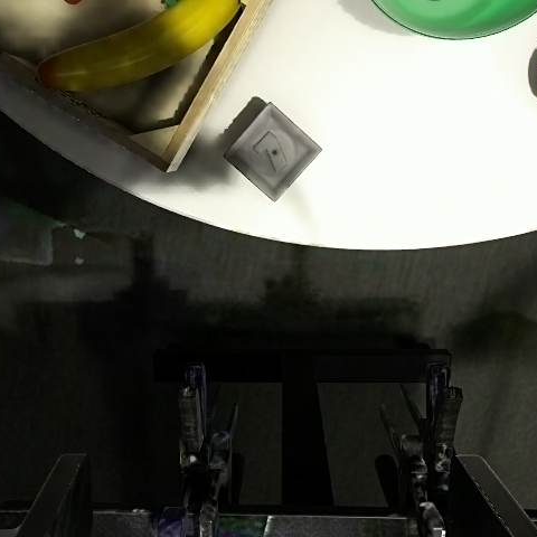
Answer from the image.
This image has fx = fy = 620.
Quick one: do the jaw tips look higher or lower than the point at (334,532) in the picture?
Higher.
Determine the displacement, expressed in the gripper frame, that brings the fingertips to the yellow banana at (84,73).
Left: 5.0 in / up: 5.5 in / forward: 13.3 in.
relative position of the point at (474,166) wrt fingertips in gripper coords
Right: 7.4 in / up: 2.7 in / forward: 14.7 in.
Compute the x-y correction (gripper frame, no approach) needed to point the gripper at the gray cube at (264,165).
Right: 0.4 in / up: 2.8 in.
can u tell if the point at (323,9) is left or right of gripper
Right.
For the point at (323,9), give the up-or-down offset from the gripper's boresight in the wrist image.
Up: 7.6 in.
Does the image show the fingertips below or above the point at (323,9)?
Below.
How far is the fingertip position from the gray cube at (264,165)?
13.4 in.
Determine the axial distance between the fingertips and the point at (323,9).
15.0 in.
